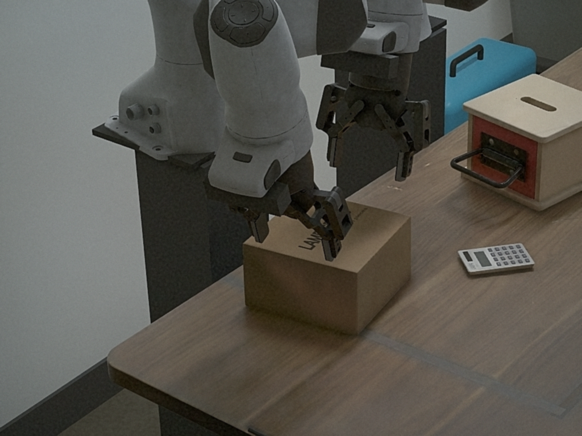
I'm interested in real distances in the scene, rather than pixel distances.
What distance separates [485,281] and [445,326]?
115 mm

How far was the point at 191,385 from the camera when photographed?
5.466 feet

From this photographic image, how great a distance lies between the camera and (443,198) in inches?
79.93

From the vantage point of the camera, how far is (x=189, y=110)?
213.3cm

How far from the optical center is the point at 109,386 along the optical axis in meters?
3.094

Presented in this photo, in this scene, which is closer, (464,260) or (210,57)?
(210,57)

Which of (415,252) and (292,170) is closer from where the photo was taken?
(292,170)

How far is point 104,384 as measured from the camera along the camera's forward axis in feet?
10.103

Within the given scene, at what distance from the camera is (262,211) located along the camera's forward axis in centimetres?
155.7

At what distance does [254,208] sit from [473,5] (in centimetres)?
47.5

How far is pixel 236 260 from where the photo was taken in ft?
7.430

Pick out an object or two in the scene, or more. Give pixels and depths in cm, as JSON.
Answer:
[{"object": "wooden box", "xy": [564, 103], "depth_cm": 202.3}, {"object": "calculator", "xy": [506, 258], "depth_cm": 187.1}]

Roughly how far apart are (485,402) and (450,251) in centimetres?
32.7

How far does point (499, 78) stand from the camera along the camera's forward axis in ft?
12.107

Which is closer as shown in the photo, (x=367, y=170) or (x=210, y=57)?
(x=210, y=57)

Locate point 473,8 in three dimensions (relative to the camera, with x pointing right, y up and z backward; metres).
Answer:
(0.230, 0.265, -1.864)

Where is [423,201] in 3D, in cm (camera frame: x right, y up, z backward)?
(18.1, 2.3, -202.5)

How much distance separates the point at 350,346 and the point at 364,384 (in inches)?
3.08
